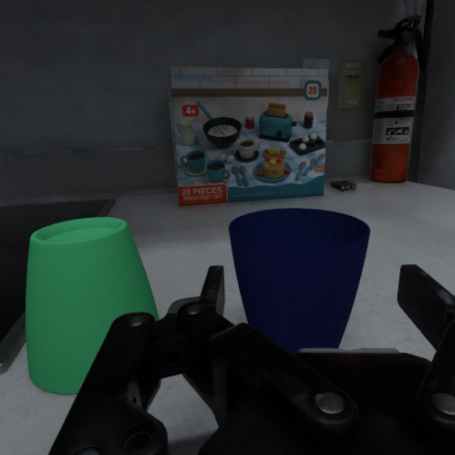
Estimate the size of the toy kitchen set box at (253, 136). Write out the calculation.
Actual size ≈ 28.5 cm
Edges: (172, 136), (325, 136)
Apparent size = 325 - 172 = 153 px
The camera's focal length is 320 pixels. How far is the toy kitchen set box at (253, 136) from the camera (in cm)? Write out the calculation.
Distance from the camera = focal length × actual size / apparent size = 320 × 28.5 / 153 = 59.6 cm
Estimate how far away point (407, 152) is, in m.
0.748
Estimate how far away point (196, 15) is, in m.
0.674
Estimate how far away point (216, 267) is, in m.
0.152
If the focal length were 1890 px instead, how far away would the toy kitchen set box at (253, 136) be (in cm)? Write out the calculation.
Distance from the camera = focal length × actual size / apparent size = 1890 × 28.5 / 153 = 352.1 cm
